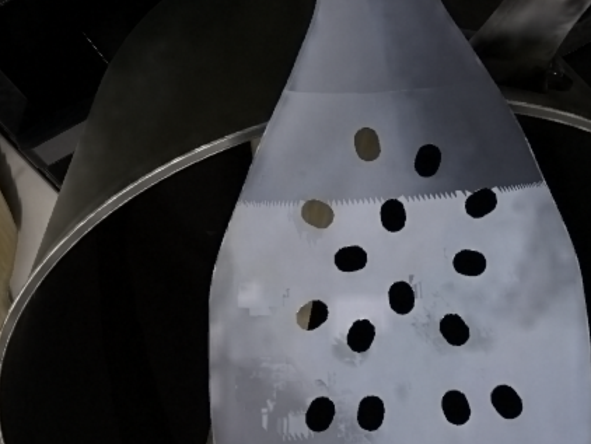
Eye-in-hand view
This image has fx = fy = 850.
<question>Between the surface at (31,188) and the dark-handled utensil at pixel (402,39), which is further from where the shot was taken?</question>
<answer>The surface at (31,188).</answer>
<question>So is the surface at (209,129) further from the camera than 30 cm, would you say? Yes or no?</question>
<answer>No.</answer>
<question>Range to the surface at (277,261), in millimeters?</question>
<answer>162 mm.</answer>
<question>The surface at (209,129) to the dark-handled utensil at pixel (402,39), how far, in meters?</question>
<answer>0.044 m.</answer>
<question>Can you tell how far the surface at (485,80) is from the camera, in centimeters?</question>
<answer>15.6 cm.</answer>
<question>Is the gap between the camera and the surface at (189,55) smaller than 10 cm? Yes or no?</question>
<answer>No.</answer>
